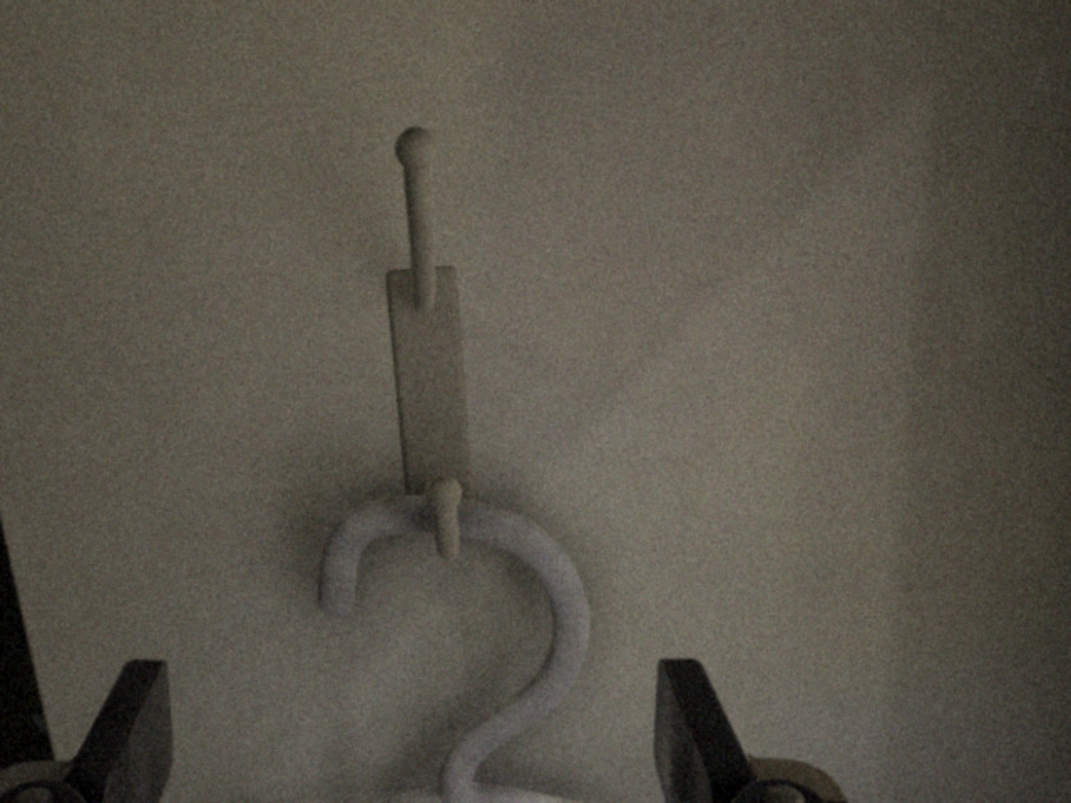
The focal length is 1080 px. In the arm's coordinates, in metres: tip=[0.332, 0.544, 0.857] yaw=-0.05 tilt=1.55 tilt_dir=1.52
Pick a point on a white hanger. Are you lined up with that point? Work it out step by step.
White hanger: pixel (509, 716)
Where the gripper would land if lowered straight down: below the image
Error right in the image ≈ 0.019 m
Error up in the image ≈ 0.062 m
Image right, in the arm's axes = (cos(yaw), sin(yaw)) = (cos(-0.05), sin(-0.05)) = (0.999, -0.050)
Image up, in the arm's axes = (-sin(yaw), cos(yaw)) = (0.050, 0.999)
Move = error right × image right + error up × image up = 0.019 × (0.999, -0.050) + 0.062 × (0.050, 0.999) = (0.022, 0.061) m
Goal = tip + move = (0.332, 0.544) + (0.022, 0.061) = (0.354, 0.605) m
Distance to move = √(0.022² + 0.061²) = 0.065 m
Lined up (within 0.02 m)? 0.065 ≥ 0.02, so no
